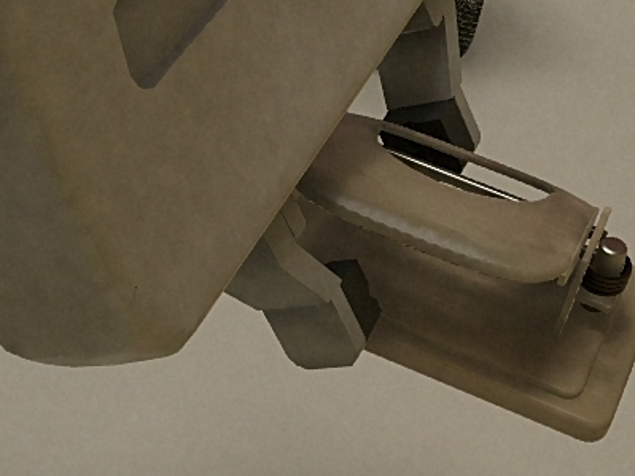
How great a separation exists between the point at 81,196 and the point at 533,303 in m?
0.138

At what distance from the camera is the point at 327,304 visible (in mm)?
317

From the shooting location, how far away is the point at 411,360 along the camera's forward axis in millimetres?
338

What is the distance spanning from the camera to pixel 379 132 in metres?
0.374

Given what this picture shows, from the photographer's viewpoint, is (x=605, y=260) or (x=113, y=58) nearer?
(x=113, y=58)

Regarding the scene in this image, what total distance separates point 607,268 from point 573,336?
0.017m

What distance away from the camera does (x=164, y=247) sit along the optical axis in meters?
0.259

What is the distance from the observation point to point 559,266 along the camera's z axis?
31.9cm

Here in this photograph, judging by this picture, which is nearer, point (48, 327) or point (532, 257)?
point (48, 327)

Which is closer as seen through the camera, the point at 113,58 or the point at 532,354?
the point at 113,58

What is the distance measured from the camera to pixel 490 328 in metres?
0.342

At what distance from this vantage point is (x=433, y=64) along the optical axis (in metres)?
0.370

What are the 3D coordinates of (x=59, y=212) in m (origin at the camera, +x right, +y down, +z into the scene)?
(-0.041, -0.004, 0.244)

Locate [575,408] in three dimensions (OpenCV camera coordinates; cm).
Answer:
(5.5, 3.6, 33.2)

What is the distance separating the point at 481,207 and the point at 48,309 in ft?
0.362

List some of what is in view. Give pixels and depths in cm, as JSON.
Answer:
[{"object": "hole punch", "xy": [532, 296], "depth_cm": 35.1}]

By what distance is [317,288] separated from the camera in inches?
12.26

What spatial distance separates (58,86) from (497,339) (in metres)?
0.136
